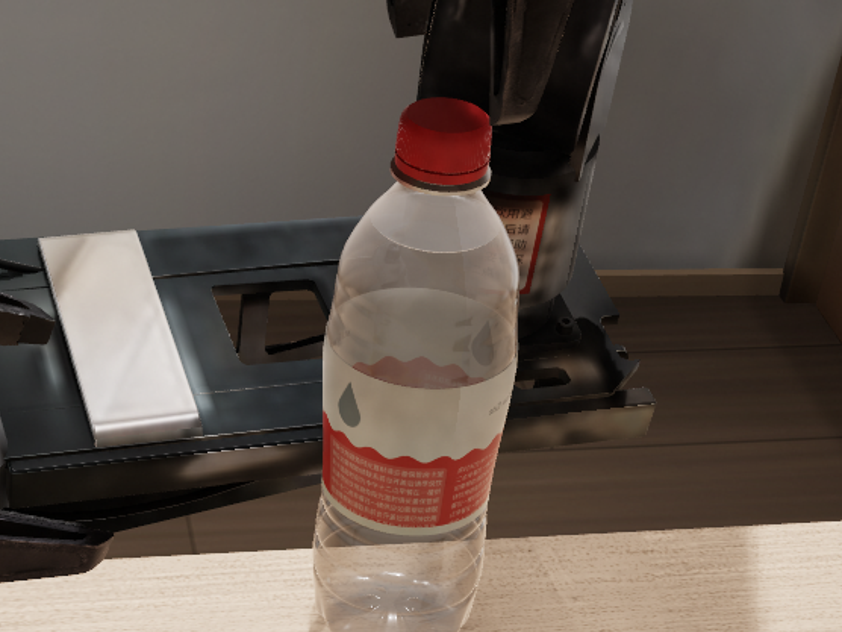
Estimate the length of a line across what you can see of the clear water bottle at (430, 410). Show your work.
Actual size ≈ 6.4 cm
Endpoints: (322, 399), (505, 419)
Size in the image = √((505 - 322)² + (419 - 399)²) = 184 px
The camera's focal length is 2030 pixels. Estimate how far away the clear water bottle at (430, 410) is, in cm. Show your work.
Distance = focal length × actual size / size in the image = 2030 × 6.4 / 184 = 70.6 cm
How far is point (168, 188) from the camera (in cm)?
234.7
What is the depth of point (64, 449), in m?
0.846
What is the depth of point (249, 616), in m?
0.776
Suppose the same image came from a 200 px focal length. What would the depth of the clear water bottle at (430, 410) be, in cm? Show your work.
Distance = focal length × actual size / size in the image = 200 × 6.4 / 184 = 7.0 cm
